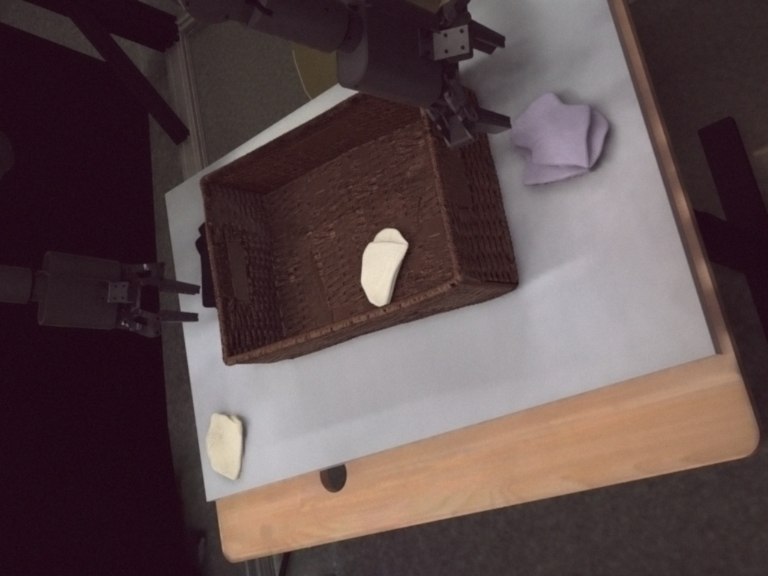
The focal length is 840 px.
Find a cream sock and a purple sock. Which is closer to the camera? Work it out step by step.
Cream sock: at (375, 263), depth ≈ 108.2 cm
Purple sock: at (561, 126), depth ≈ 92.3 cm
Comparison: 92.3 < 108.2
Closer: purple sock
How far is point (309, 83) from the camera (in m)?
1.594
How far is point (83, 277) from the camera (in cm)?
112.5
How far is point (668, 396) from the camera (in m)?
0.868
